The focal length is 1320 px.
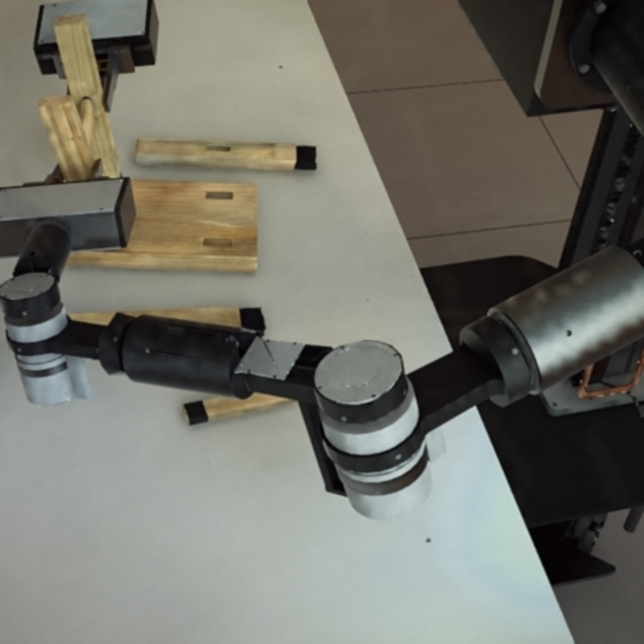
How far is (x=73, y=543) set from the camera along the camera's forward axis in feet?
4.289

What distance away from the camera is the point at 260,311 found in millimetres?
1520

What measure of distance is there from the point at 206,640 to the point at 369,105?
1.971m

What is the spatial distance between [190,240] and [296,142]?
0.859 feet

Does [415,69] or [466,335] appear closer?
[466,335]

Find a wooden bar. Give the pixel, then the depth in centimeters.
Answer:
[245,157], 169.8 centimeters

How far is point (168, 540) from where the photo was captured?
1.318m

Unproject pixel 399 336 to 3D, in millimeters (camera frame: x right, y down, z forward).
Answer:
(91, 17, 1532)

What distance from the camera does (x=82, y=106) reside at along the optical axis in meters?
1.521

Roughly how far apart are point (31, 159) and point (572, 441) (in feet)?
2.913

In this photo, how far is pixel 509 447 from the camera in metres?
1.957

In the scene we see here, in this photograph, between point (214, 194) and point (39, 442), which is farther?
point (214, 194)

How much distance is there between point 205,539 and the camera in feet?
4.337

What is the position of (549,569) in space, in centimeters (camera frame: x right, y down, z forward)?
(35.3, 38.2, 203.9)

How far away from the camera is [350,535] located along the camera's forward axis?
133.8cm

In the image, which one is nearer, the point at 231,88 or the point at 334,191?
the point at 334,191

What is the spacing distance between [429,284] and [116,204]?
940 millimetres

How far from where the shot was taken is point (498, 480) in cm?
140.0
